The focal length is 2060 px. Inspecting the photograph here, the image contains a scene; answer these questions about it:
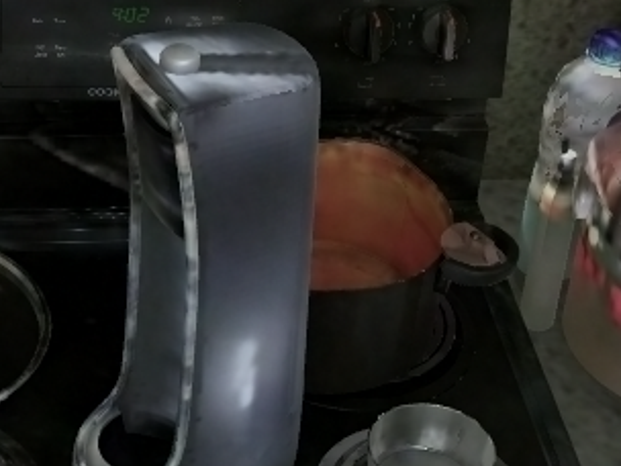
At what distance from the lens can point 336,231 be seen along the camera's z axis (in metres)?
2.02

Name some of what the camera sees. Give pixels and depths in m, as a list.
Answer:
- tall blue-grey appliance [225,254]: 1.604 m
- steel bowl [425,452]: 1.821 m

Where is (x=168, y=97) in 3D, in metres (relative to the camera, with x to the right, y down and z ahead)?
(-0.105, -0.100, 1.520)

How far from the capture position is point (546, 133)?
2009 mm

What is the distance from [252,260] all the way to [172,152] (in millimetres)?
118

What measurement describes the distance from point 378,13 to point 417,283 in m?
0.29

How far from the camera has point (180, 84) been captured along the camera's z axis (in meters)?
1.53

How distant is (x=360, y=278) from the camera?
200.4cm

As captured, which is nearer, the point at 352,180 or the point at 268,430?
the point at 268,430

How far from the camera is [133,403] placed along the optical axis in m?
1.79

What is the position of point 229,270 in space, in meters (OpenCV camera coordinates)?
(-0.063, 0.030, 1.616)

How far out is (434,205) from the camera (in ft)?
6.34

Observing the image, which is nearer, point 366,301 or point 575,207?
point 366,301

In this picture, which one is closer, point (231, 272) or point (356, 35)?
point (231, 272)

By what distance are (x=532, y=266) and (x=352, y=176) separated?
0.21 meters

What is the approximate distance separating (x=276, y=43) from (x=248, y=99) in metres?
0.08

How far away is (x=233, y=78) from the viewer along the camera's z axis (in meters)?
1.54

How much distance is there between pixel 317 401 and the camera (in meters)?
1.88
